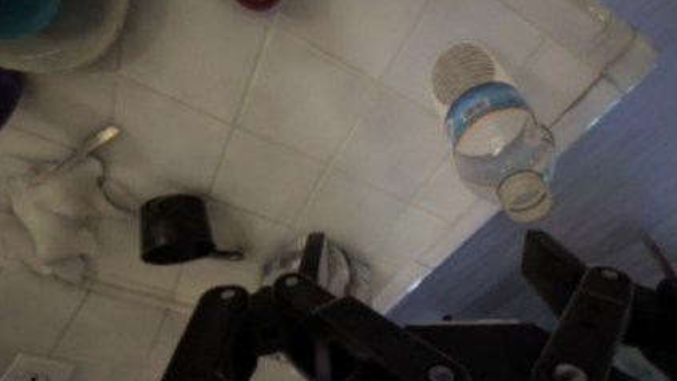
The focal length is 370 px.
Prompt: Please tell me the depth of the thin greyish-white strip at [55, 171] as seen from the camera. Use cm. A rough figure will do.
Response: 40 centimetres

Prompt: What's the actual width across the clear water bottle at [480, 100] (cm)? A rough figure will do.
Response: 6 centimetres

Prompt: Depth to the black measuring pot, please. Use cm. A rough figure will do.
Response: 39 centimetres

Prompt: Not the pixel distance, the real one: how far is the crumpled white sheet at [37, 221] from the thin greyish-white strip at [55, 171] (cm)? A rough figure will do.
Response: 10 centimetres

